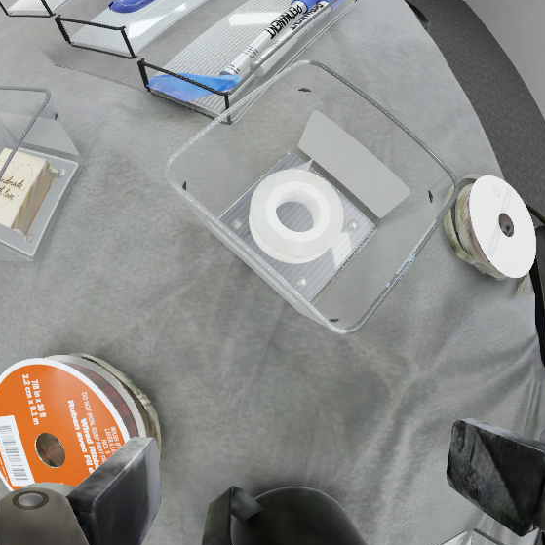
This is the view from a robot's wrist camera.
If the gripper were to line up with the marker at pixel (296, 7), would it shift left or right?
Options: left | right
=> right
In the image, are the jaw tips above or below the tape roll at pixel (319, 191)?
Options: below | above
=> below
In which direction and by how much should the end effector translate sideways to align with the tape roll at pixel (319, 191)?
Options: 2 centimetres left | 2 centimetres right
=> 2 centimetres right
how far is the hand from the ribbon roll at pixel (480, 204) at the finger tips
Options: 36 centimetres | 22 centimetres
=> 22 centimetres
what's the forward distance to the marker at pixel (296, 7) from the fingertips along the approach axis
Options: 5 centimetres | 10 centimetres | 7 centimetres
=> 7 centimetres
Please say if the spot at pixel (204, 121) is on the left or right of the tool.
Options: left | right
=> left
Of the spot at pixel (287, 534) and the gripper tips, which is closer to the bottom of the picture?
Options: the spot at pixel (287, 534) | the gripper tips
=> the spot at pixel (287, 534)
